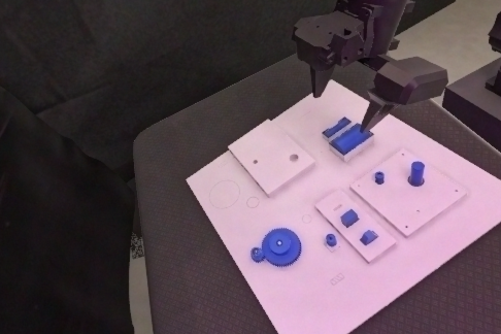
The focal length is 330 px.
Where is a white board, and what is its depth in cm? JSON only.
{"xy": [294, 148], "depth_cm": 62.4}
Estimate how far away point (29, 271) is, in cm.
94.3
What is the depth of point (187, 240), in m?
0.614
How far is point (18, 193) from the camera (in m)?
0.992
